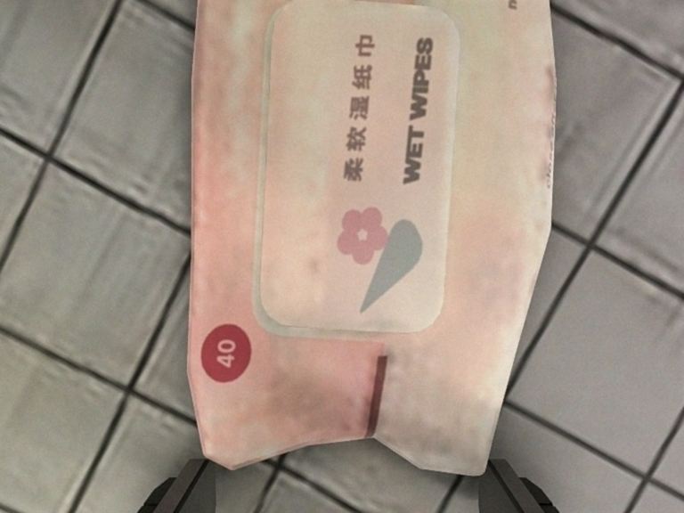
(1) In terms of distance to the camera, which is greater: the spot at [274, 190] or the spot at [462, 495]?
Solution: The spot at [462, 495].
(2) What's the distance from my viewpoint to the spot at [181, 452] in meters? A rough figure will do.
Solution: Approx. 0.12 m.
(3) depth from camera for the spot at [479, 361]
Answer in meters. A rough figure will do.
Solution: Approx. 0.09 m.
(4) How far is the spot at [647, 271] from me, looking through this camera in meters? A rough figure will do.
Solution: Approx. 0.11 m.
(5) camera to the spot at [82, 69] distance pls
Answer in meters. A rough figure will do.
Solution: Approx. 0.11 m.
(6) Camera-to-spot at [447, 493] range in meters? A rough figure will do.
Solution: Approx. 0.12 m.
(7) The spot at [462, 495] from the spot at [181, 452], distance in meters? A rough figure will do.
Solution: Approx. 0.10 m.
